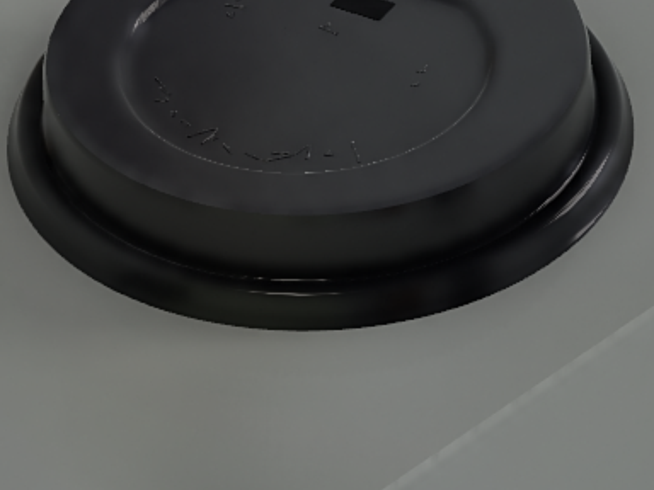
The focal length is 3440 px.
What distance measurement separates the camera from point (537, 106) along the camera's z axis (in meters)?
0.480

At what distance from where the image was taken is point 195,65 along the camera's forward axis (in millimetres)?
493

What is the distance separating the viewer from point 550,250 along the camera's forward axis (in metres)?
0.477

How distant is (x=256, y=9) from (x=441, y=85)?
0.110ft

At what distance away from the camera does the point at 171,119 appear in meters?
0.483

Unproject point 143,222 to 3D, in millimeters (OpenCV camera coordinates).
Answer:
(-25, -3, 473)

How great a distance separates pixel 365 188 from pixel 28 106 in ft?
0.199

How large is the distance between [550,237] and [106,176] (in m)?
0.062

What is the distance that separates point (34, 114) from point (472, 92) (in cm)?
6.5

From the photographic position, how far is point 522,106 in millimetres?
480

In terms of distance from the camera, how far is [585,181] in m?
0.482

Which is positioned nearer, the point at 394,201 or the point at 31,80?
the point at 394,201

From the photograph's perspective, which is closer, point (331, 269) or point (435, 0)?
point (331, 269)

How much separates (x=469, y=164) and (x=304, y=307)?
0.098ft

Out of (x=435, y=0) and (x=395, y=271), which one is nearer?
(x=395, y=271)

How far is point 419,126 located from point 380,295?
2.7 centimetres

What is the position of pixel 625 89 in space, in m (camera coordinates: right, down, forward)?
(0.044, -0.023, 0.506)

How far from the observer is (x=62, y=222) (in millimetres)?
481

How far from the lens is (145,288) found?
47.3 centimetres

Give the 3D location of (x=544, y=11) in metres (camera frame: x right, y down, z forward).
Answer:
(0.031, -0.034, 0.498)

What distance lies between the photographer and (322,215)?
46.3 cm
